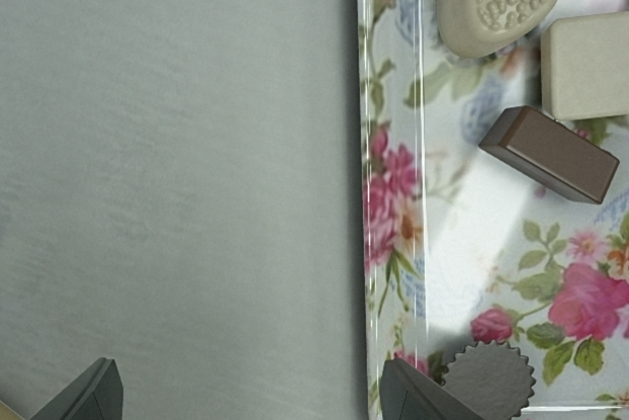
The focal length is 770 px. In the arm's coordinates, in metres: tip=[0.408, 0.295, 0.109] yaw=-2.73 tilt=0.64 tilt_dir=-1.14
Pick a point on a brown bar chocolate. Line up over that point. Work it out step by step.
Brown bar chocolate: pixel (522, 135)
Spot straight below the gripper: (248, 235)
Gap right in the image ≈ 0.076 m
Gap up in the image ≈ 0.030 m
Image right, in the arm's axes = (cos(yaw), sin(yaw)) = (cos(-2.73), sin(-2.73)) = (-0.916, -0.400)
Image up, in the arm's axes = (-sin(yaw), cos(yaw)) = (0.400, -0.916)
Move = gap right * image right + gap up * image up = 0.076 * (-0.916, -0.400) + 0.030 * (0.400, -0.916) = (-0.058, -0.058) m
Target = tip + move = (0.408, 0.295) + (-0.058, -0.058) = (0.350, 0.237) m
Length of the move = sqrt((-0.058)^2 + (-0.058)^2) = 0.082 m
Already lined up (within 0.02 m)? 0.082 >= 0.02, so no
